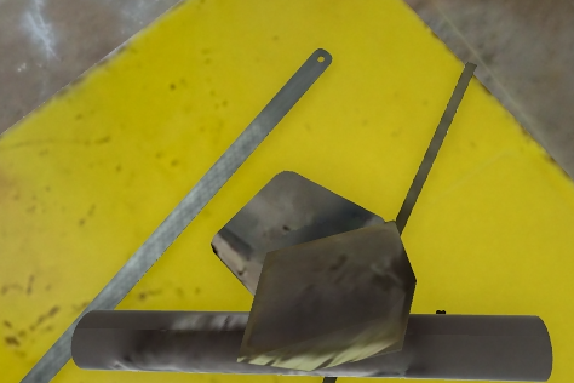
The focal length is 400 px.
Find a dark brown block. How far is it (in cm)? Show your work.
Pixel: (345, 274)
Edges: (247, 323), (416, 280)
Apparent size = sqrt((416 - 247)**2 + (323 - 280)**2) = 174 px
Real size ~ 7.3 cm
Depth = focal length * real size / apparent size = 400 * 7.3 / 174 = 16.8 cm
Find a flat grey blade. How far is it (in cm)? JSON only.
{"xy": [116, 285], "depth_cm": 22.7}
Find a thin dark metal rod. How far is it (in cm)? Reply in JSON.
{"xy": [426, 161], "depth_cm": 22.4}
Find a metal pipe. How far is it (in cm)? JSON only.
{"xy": [156, 349], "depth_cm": 19.1}
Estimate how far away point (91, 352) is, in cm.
19.4
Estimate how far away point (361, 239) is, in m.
0.175
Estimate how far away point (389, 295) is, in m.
0.159
